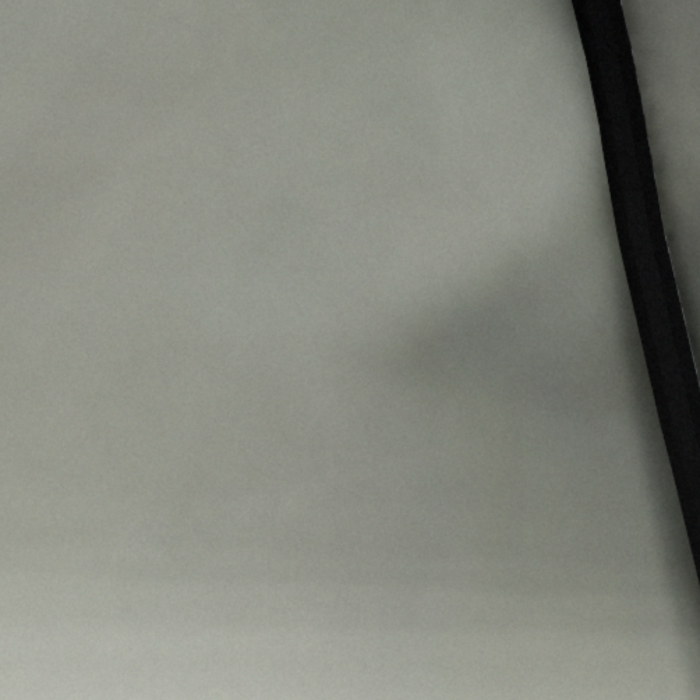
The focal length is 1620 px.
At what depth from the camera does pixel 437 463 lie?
138mm

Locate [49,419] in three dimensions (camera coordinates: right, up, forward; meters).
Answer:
(-0.024, -0.006, 0.130)

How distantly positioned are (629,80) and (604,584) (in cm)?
4.4

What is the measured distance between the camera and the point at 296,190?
0.14 meters

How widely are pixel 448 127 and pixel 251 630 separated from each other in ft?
0.15

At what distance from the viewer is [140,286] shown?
13.2 centimetres

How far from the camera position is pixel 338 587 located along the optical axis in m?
0.14

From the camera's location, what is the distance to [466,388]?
0.14 meters

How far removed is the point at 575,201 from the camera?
141mm

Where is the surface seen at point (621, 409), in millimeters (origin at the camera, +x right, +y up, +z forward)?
(24, -5, 142)

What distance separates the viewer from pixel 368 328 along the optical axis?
13.7 cm

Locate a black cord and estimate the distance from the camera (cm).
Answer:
(624, 131), 14.0 cm

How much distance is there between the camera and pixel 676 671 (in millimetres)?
144

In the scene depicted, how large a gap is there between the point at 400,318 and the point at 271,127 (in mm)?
19

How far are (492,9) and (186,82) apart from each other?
27 mm
